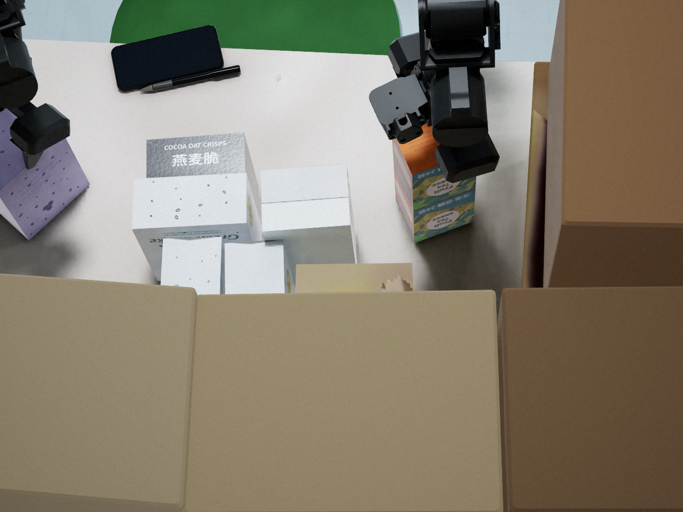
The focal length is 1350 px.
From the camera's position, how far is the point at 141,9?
2.293 m

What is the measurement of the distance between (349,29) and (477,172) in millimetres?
840

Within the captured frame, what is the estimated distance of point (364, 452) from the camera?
1.194m

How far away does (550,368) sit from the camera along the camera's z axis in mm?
1214

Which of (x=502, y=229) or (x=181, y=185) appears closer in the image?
(x=181, y=185)

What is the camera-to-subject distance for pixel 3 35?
1489 millimetres

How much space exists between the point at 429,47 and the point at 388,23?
0.866 metres

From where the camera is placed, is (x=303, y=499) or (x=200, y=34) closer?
(x=303, y=499)

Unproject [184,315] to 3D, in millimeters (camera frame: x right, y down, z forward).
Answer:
(-147, 56, 1256)

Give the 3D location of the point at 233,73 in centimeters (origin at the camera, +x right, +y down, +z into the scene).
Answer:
(-14.8, -25.1, 184.9)

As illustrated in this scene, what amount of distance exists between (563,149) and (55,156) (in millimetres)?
714

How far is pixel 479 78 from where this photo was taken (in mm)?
1380

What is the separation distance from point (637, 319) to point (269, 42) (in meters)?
1.166

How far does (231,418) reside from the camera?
47.88 inches

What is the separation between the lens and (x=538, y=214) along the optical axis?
1480mm

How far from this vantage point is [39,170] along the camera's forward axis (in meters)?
1.684

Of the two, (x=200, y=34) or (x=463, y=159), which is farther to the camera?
(x=200, y=34)
